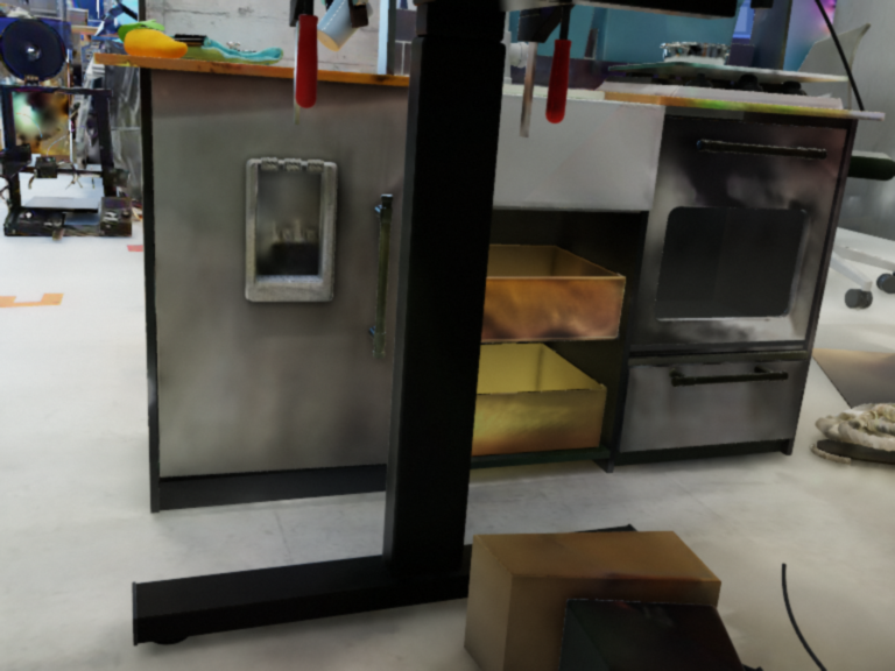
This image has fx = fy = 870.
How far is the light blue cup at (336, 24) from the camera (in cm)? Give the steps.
True span ≈ 5.3 cm
Edge pixels: (321, 42), (349, 11)
Apparent span = sqrt((349 - 321)^2 + (42 - 11)^2) = 42 px
Distance from the camera = focal length * true span / apparent span = 870 * 5.3 / 42 = 109.8 cm
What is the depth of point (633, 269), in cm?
127.4
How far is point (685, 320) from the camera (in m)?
1.341
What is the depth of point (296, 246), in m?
1.119
